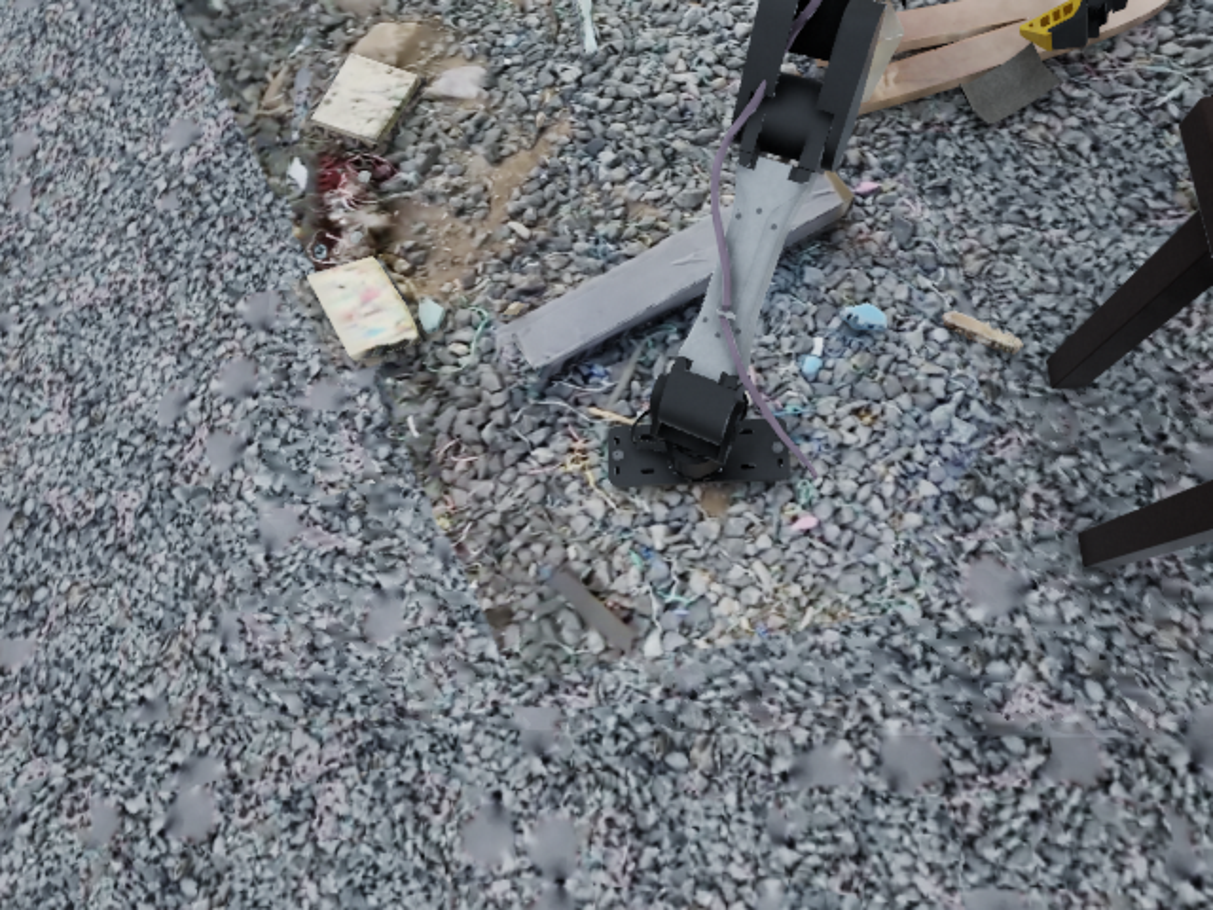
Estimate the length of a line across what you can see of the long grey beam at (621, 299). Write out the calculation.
True size ≈ 6.5 cm
Edges: (611, 279), (637, 327)
Size in pixels = √((637 - 611)² + (327 - 279)²) = 55 px
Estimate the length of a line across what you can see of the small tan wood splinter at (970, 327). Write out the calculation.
True size ≈ 8.7 cm
Edges: (942, 315), (1019, 348)
Size in pixels = √((1019 - 942)² + (348 - 315)²) = 84 px
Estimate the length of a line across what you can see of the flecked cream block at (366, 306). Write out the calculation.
True size ≈ 9.0 cm
Edges: (333, 325), (396, 291)
Size in pixels = √((396 - 333)² + (325 - 291)²) = 72 px
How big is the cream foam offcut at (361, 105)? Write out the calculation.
True size ≈ 12.2 cm
Edges: (345, 134), (387, 64)
Size in pixels = √((387 - 345)² + (134 - 64)²) = 82 px
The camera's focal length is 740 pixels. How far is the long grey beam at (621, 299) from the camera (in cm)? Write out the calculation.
Distance from the camera = focal length × true size / size in pixels = 740 × 6.5 / 55 = 87.5 cm
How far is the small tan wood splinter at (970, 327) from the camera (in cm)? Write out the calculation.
Distance from the camera = focal length × true size / size in pixels = 740 × 8.7 / 84 = 76.6 cm
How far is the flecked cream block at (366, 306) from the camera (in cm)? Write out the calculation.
Distance from the camera = focal length × true size / size in pixels = 740 × 9.0 / 72 = 92.5 cm
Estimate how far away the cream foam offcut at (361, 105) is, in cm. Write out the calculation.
Distance from the camera = focal length × true size / size in pixels = 740 × 12.2 / 82 = 110.1 cm
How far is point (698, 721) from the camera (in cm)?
76.3
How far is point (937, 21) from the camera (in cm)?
92.7
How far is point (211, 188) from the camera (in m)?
1.069
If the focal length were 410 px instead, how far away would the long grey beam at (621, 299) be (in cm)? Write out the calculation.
Distance from the camera = focal length × true size / size in pixels = 410 × 6.5 / 55 = 48.5 cm
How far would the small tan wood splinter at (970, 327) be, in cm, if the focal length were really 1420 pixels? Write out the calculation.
Distance from the camera = focal length × true size / size in pixels = 1420 × 8.7 / 84 = 147.1 cm
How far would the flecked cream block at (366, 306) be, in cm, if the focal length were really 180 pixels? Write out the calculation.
Distance from the camera = focal length × true size / size in pixels = 180 × 9.0 / 72 = 22.5 cm
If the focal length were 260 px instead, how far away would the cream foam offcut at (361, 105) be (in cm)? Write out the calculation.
Distance from the camera = focal length × true size / size in pixels = 260 × 12.2 / 82 = 38.7 cm
